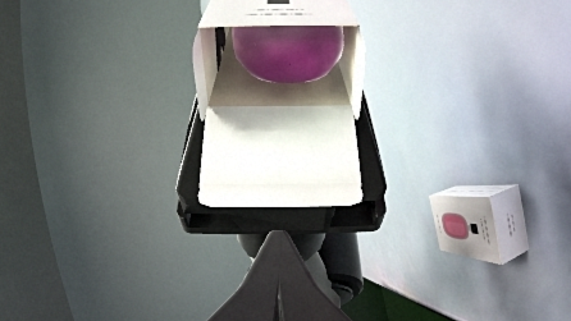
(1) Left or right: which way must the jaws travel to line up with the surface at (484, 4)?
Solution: right
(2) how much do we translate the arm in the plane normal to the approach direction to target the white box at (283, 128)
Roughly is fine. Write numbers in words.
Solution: right zero centimetres; up two centimetres
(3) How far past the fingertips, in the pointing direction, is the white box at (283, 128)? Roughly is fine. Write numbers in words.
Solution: three centimetres
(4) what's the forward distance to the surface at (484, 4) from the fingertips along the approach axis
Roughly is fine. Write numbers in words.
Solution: sixteen centimetres
